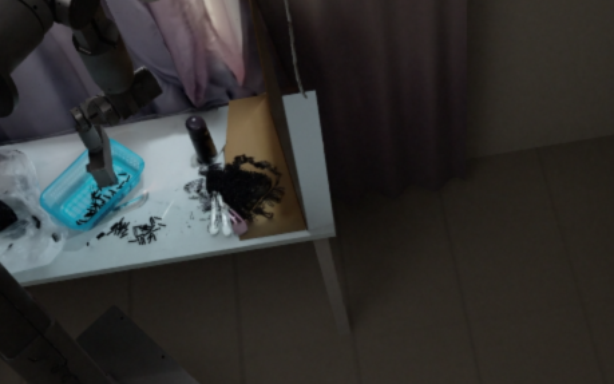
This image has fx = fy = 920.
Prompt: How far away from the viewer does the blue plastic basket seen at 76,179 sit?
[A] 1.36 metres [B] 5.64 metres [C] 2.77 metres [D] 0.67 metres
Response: C

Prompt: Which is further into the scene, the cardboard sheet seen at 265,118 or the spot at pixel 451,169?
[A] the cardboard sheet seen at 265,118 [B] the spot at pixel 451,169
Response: B

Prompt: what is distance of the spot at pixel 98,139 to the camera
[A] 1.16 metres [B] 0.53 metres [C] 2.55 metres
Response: C

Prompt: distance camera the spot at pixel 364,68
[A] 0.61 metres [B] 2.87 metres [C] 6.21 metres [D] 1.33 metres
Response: B

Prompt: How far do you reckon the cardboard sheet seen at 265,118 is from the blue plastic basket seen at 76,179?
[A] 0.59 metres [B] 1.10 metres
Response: A

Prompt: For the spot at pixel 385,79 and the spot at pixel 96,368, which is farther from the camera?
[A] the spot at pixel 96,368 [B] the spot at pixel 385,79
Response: B

